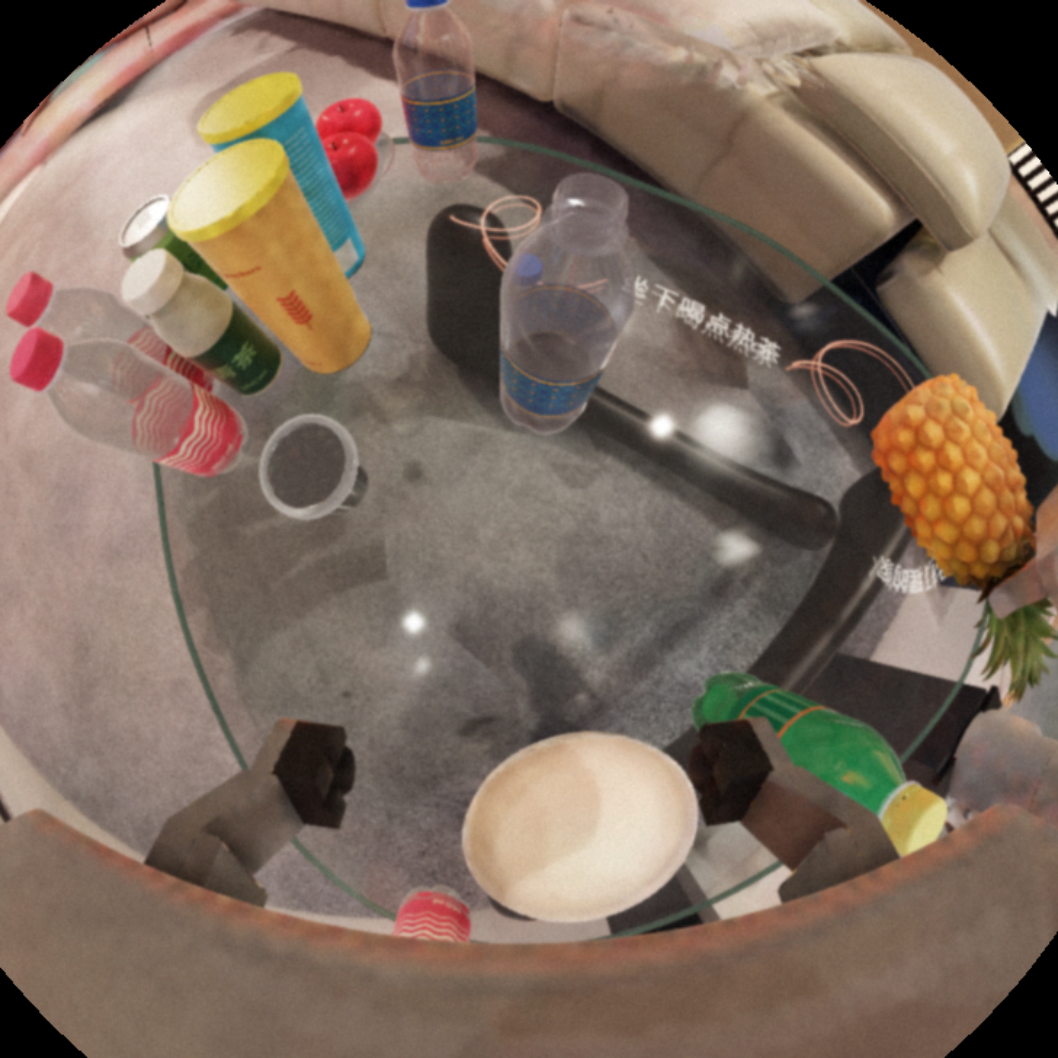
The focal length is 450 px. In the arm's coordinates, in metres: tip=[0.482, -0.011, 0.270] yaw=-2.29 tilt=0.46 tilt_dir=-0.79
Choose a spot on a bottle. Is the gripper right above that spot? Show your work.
Bottle: pixel (442, 115)
Where the gripper would land: (507, 618)
Error right in the picture ≈ -0.058 m
Error up in the picture ≈ 0.411 m
Picture right, in the arm's axes = (cos(yaw), sin(yaw)) = (cos(-2.29), sin(-2.29)) = (-0.659, -0.752)
Picture up, in the arm's axes = (-sin(yaw), cos(yaw)) = (0.752, -0.659)
Move = error right × picture right + error up × picture up = -0.058 × (-0.659, -0.752) + 0.411 × (0.752, -0.659) = (0.347, -0.227) m
Target = tip + move = (0.482, -0.011) + (0.347, -0.227) = (0.829, -0.238) m
Distance to move = √(0.347² + (-0.227)²) = 0.415 m
Lined up (within 0.02 m)? 0.415 ≥ 0.02, so no
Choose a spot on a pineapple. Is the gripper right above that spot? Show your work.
Pineapple: pixel (980, 544)
Where the gripper would land: (507, 618)
Error right in the picture ≈ 0.271 m
Error up in the picture ≈ 0.050 m
Picture right, in the arm's axes = (cos(yaw), sin(yaw)) = (cos(-2.29), sin(-2.29)) = (-0.659, -0.752)
Picture up, in the arm's axes = (-sin(yaw), cos(yaw)) = (0.752, -0.659)
Move = error right × picture right + error up × picture up = 0.271 × (-0.659, -0.752) + 0.050 × (0.752, -0.659) = (-0.141, -0.237) m
Target = tip + move = (0.482, -0.011) + (-0.141, -0.237) = (0.341, -0.248) m
Distance to move = √((-0.141)² + (-0.237)²) = 0.276 m
Lined up (within 0.02 m)? 0.276 ≥ 0.02, so no
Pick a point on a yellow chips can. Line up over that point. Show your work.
Yellow chips can: pixel (291, 263)
Where the gripper would land: (507, 618)
Error right in the picture ≈ -0.125 m
Error up in the picture ≈ 0.208 m
Picture right, in the arm's axes = (cos(yaw), sin(yaw)) = (cos(-2.29), sin(-2.29)) = (-0.659, -0.752)
Picture up, in the arm's axes = (-sin(yaw), cos(yaw)) = (0.752, -0.659)
Move = error right × picture right + error up × picture up = -0.125 × (-0.659, -0.752) + 0.208 × (0.752, -0.659) = (0.239, -0.043) m
Target = tip + move = (0.482, -0.011) + (0.239, -0.043) = (0.721, -0.054) m
Distance to move = √(0.239² + (-0.043)²) = 0.243 m
Lined up already (within 0.02 m)? 0.243 ≥ 0.02, so no
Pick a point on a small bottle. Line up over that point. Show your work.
Small bottle: pixel (196, 314)
Where the gripper would land: (507, 618)
Error right in the picture ≈ -0.202 m
Error up in the picture ≈ 0.199 m
Picture right, in the arm's axes = (cos(yaw), sin(yaw)) = (cos(-2.29), sin(-2.29)) = (-0.659, -0.752)
Picture up, in the arm's axes = (-sin(yaw), cos(yaw)) = (0.752, -0.659)
Move = error right × picture right + error up × picture up = -0.202 × (-0.659, -0.752) + 0.199 × (0.752, -0.659) = (0.283, 0.021) m
Target = tip + move = (0.482, -0.011) + (0.283, 0.021) = (0.765, 0.010) m
Distance to move = √(0.283² + 0.021²) = 0.284 m
Lined up already (within 0.02 m)? 0.284 ≥ 0.02, so no
